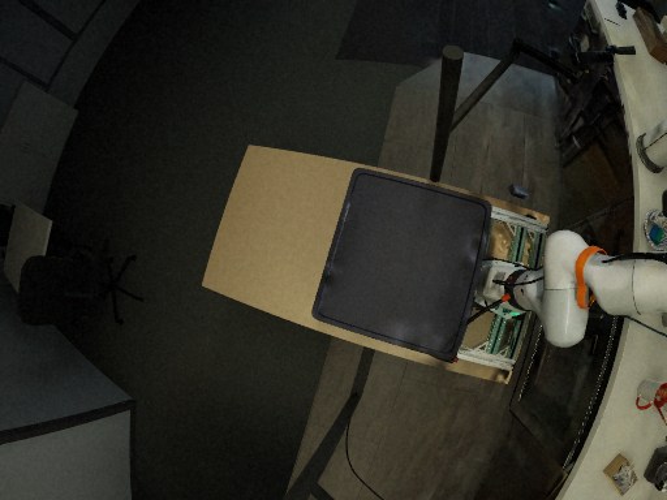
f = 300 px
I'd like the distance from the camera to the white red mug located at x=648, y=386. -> 21.7 inches.
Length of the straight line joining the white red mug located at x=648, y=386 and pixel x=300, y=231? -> 55.4 inches.
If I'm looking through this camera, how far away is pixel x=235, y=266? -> 43.9 inches.
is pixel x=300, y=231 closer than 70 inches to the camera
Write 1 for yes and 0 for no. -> 1
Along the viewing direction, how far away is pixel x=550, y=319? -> 20.1 inches.
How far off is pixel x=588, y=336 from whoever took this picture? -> 33.8 inches.
